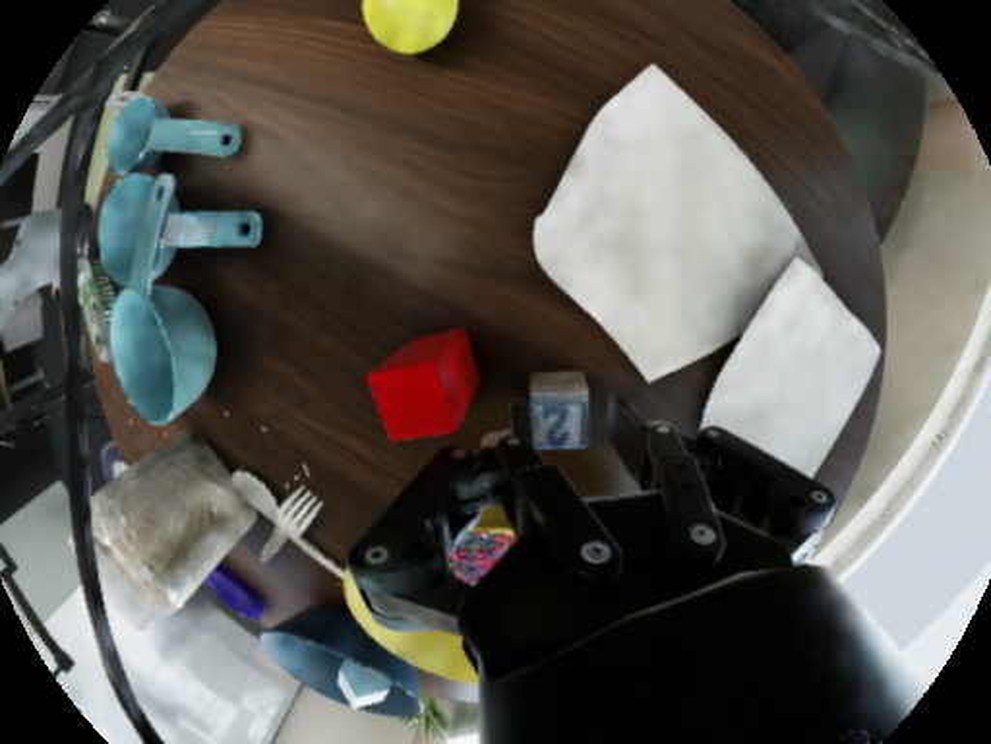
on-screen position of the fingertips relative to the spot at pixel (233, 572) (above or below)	above
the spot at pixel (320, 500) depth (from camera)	23.8 cm
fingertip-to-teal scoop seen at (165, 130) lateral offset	left by 25.1 cm
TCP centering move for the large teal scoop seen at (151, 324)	left by 28.9 cm / up by 4.5 cm
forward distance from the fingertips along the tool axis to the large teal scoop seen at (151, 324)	4.2 cm
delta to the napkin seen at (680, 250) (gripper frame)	right by 5.7 cm / up by 7.7 cm / forward by 1.3 cm
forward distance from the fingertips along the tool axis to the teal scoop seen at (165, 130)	3.1 cm
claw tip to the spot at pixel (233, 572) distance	41.9 cm
